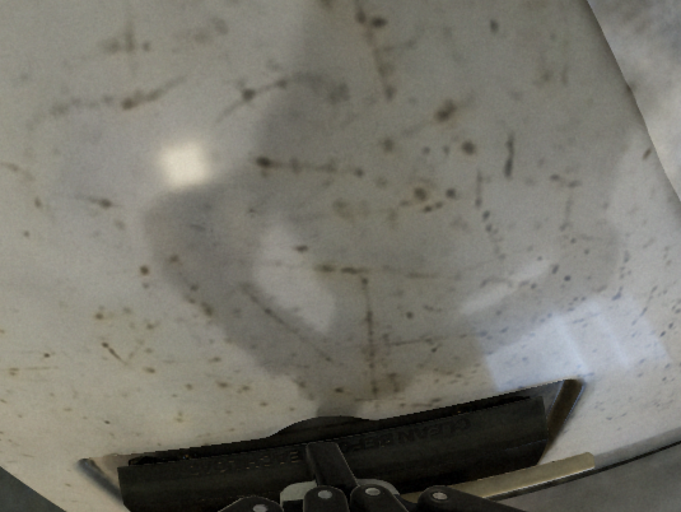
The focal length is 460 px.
> Is the spot at 119,305 more distant from the camera than 60 mm?
yep
> What's the range from the camera to the spot at 154,367, in mm? Use a full sentence.
The z-distance from the camera to the spot at 154,367 is 127 mm.
> Find out if the spot at 654,308 is farther than 79 mm from the camera
yep
> Could you tell me how far apart the spot at 654,308 and the spot at 251,228 really are, in mm? Use a full sentence.
A straight line from the spot at 654,308 to the spot at 251,228 would be 148 mm long.
> What's the distance to the spot at 577,344 from the camera position, in mm? Use a full sentence.
Looking through the camera, the spot at 577,344 is about 151 mm away.
